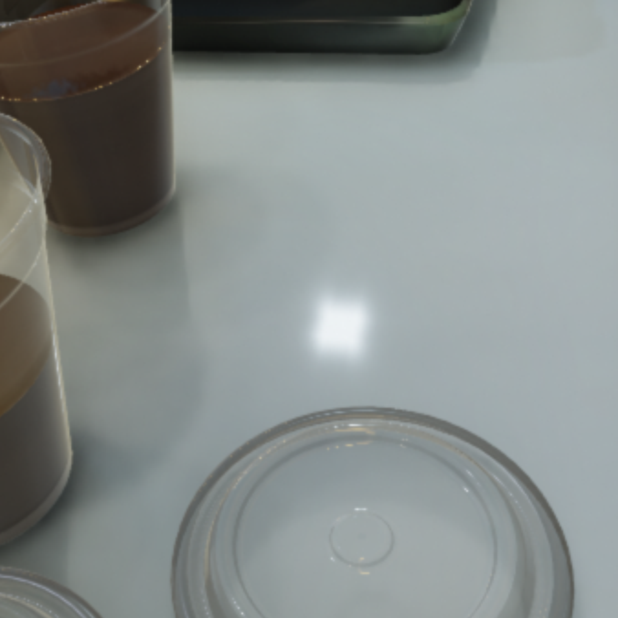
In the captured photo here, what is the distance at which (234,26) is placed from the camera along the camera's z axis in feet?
1.42

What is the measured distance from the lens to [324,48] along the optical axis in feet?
1.44

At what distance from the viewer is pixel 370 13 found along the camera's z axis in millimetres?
459

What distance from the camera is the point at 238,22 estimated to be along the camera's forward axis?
1.421 ft

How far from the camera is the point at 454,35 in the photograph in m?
0.43
